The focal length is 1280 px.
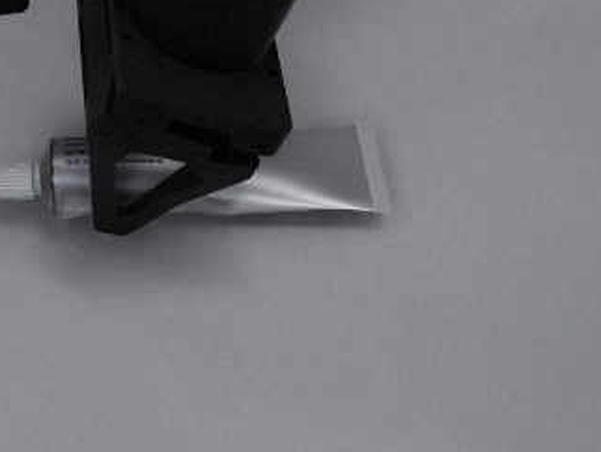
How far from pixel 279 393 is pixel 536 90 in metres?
0.205

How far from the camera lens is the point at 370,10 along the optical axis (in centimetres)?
63.6

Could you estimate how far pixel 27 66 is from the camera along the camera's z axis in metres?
0.606

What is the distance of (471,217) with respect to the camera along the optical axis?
552 mm

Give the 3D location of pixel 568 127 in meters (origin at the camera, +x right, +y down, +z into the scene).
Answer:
(0.121, -0.044, 0.588)

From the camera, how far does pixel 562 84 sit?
605 millimetres

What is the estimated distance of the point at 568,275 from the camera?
1.750ft

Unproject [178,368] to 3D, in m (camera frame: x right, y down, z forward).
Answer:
(-0.048, 0.056, 0.499)

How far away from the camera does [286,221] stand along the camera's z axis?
549 millimetres

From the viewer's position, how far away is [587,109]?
0.596 meters

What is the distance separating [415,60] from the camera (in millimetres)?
614

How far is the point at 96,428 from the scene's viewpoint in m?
0.481

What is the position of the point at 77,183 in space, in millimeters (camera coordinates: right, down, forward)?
(-91, -17, 519)

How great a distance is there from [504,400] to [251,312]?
0.107 metres
